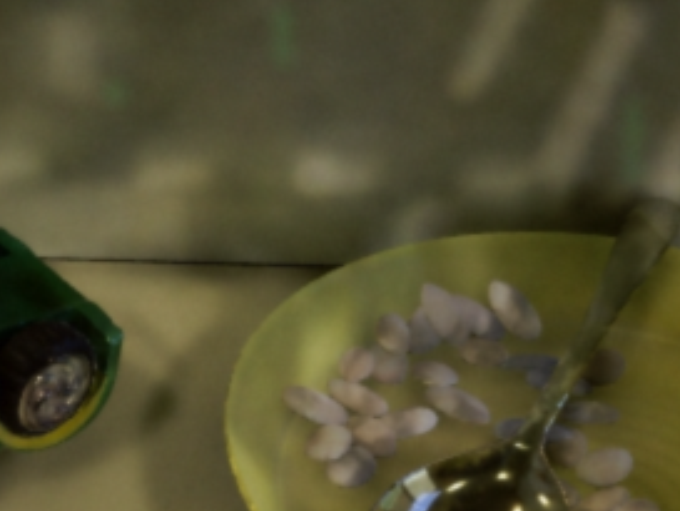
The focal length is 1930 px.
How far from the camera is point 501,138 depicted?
1.713ft

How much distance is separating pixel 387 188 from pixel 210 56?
6.3 cm

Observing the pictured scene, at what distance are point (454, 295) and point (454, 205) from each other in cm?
3.5

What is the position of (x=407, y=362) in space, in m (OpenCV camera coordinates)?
(0.017, 0.027, 0.488)

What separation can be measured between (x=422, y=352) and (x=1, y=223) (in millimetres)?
119

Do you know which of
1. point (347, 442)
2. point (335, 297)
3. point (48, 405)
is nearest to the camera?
point (48, 405)

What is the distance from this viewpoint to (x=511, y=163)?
52.7cm

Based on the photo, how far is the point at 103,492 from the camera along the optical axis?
44.0 cm

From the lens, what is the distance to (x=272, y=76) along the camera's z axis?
504mm

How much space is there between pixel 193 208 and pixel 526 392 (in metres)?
0.104

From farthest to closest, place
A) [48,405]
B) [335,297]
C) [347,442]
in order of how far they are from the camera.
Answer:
[335,297]
[347,442]
[48,405]

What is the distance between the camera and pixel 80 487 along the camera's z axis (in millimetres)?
441

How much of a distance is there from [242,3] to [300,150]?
0.046 metres

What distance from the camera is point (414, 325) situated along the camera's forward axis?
0.496m

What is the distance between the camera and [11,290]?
43.2 centimetres

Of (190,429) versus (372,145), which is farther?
(372,145)

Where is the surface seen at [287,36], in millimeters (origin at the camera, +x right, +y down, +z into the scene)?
(-13, -57, 499)

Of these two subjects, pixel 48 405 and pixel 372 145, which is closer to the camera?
pixel 48 405

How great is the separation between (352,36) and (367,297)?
0.222 feet

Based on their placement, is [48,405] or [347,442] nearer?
[48,405]

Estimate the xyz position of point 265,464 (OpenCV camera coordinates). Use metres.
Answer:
(-0.017, 0.048, 0.442)

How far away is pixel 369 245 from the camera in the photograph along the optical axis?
21.02 inches

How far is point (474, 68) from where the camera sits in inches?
20.09
